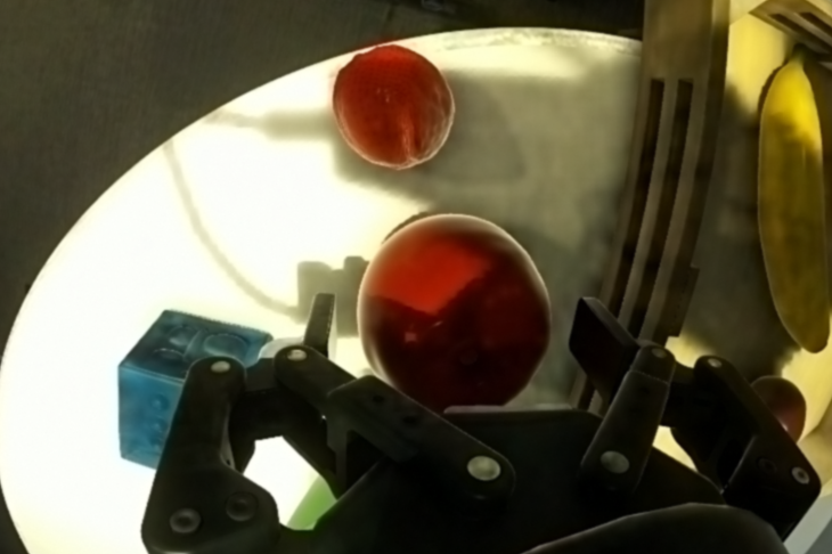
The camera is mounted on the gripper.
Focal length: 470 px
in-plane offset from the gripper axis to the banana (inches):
right by 6.6, up by 1.7
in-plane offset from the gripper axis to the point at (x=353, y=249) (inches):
left by 1.5, up by 0.3
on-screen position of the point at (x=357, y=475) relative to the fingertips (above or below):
below
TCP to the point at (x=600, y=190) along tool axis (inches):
1.6
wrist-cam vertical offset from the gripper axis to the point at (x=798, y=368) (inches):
down by 2.5
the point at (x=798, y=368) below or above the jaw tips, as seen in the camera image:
below
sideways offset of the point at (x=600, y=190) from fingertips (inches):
right by 2.9
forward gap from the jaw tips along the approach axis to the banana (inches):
0.3
